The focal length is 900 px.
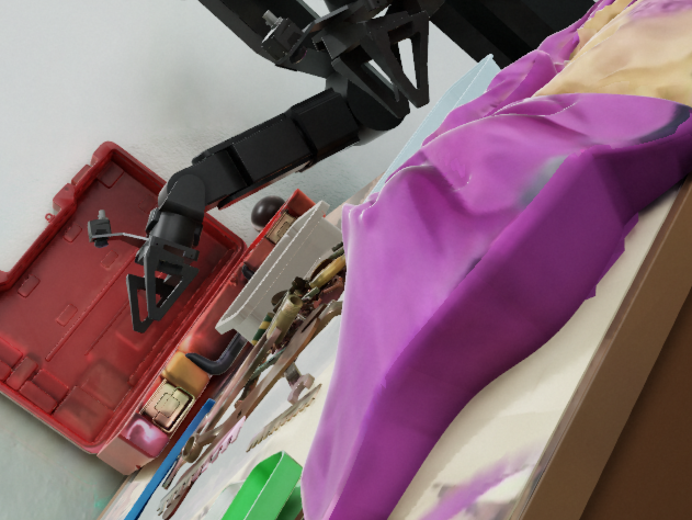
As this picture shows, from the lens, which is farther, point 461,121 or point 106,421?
point 106,421

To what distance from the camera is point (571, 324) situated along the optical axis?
1.335 ft

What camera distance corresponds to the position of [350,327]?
18.80 inches

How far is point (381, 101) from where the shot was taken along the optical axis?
0.82 metres

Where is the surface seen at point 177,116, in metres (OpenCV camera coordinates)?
(-0.286, -0.243, 1.533)

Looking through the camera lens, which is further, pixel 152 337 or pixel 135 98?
pixel 135 98

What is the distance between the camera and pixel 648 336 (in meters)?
0.38

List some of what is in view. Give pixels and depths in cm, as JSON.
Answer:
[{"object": "toothed metal strip", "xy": [274, 425], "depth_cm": 74.6}, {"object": "patterned covering", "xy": [537, 399], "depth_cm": 38.4}, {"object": "purple cloth", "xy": [525, 242], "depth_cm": 39.0}]

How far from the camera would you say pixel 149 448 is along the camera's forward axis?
1.06 m

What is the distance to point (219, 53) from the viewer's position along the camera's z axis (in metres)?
1.59

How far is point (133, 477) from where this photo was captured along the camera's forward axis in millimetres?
1265

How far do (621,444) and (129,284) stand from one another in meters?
0.92

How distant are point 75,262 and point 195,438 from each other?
2.043 feet

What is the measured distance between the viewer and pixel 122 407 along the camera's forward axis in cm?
134.6

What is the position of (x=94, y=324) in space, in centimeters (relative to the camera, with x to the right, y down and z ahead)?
(-38.6, 9.9, 139.1)

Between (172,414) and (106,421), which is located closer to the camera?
(172,414)

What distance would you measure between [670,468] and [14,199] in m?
1.22

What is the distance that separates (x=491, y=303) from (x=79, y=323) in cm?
109.2
